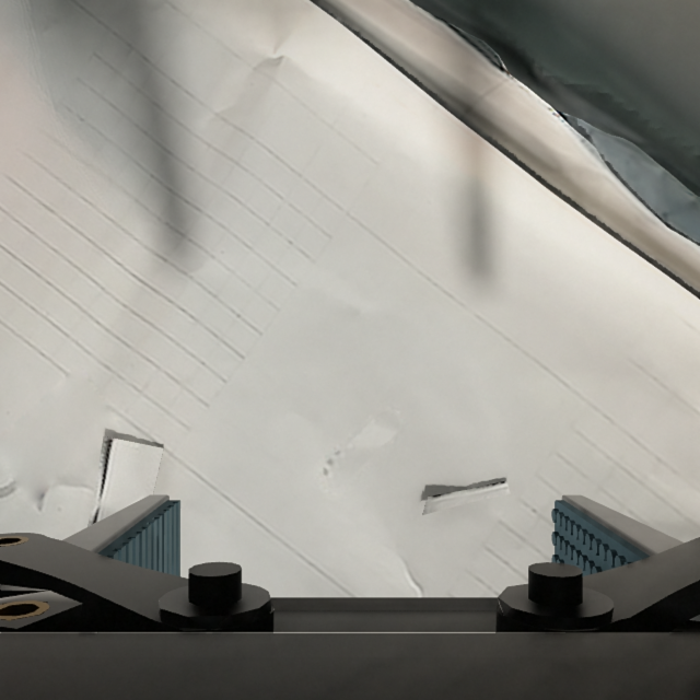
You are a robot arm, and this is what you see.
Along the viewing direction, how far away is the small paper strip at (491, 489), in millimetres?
approximately 248 millimetres
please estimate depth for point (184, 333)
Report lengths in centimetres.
approximately 25 centimetres
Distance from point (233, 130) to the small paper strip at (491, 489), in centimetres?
approximately 14 centimetres
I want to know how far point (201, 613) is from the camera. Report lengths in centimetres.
approximately 7 centimetres
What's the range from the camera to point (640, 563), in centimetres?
approximately 10 centimetres
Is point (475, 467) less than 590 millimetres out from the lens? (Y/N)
Y
